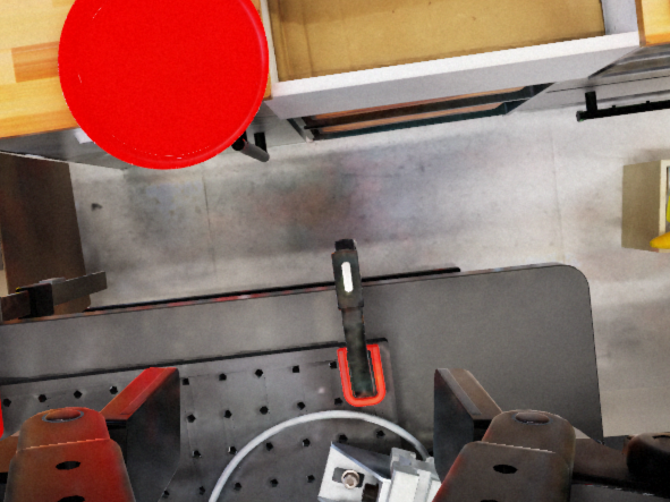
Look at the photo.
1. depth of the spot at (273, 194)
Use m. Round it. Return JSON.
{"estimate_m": 1.16}
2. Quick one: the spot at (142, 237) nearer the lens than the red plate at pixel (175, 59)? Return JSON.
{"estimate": false}
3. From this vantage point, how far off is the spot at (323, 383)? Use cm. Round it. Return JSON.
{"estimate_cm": 44}
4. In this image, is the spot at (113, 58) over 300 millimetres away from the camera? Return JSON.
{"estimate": true}
